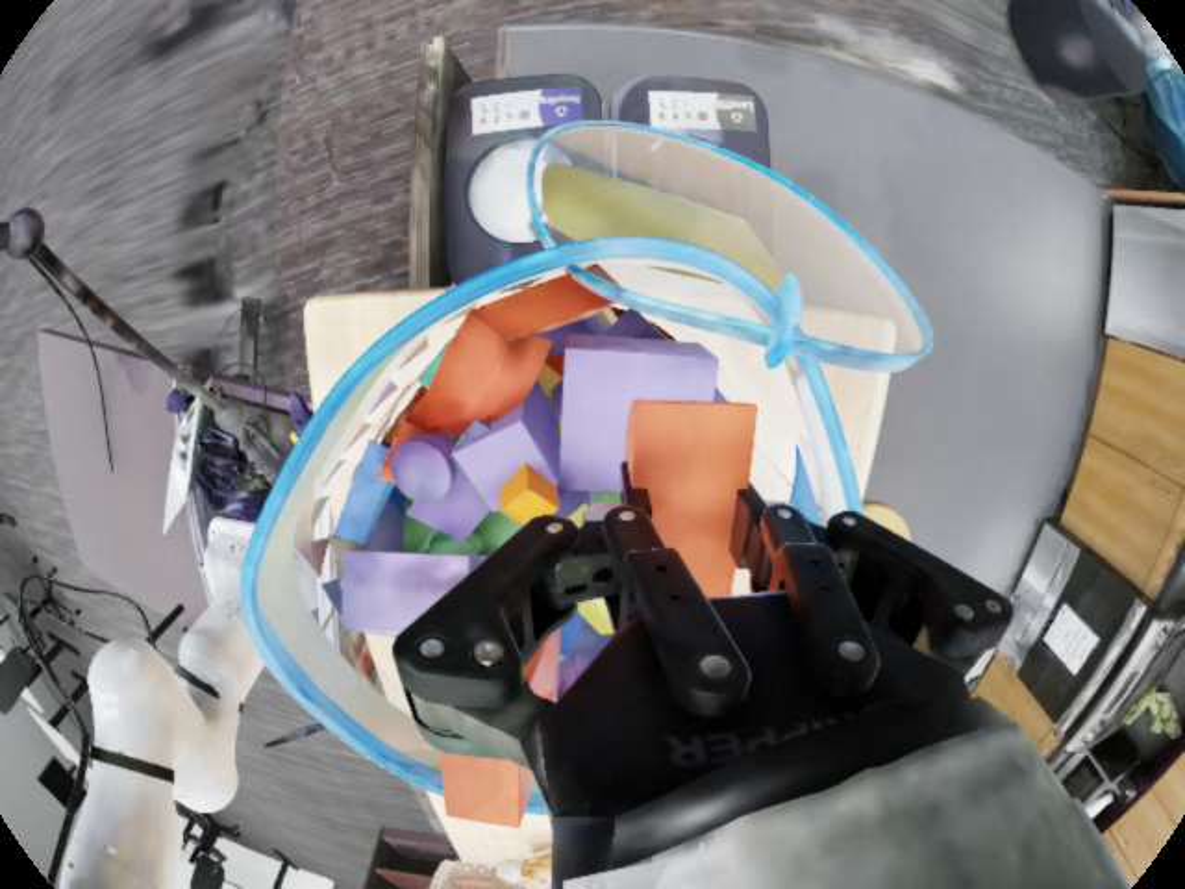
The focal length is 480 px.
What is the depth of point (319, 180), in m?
1.17
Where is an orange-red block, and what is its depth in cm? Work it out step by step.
Location: (463, 393)
Endpoints: (439, 363), (523, 398)
Size in the image = √((523 - 439)² + (398 - 363)²) = 91 px
True size ≈ 4.4 cm
Distance = focal length × true size / size in the image = 480 × 4.4 / 91 = 23.2 cm
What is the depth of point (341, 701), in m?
0.21
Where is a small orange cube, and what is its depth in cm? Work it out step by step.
Location: (532, 491)
Endpoints: (512, 519), (545, 478)
Size in the image = √((545 - 512)² + (519 - 478)²) = 53 px
True size ≈ 2.5 cm
Distance = focal length × true size / size in the image = 480 × 2.5 / 53 = 22.6 cm
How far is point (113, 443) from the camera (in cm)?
57.8
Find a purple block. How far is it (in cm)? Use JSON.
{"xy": [471, 510], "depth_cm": 24.4}
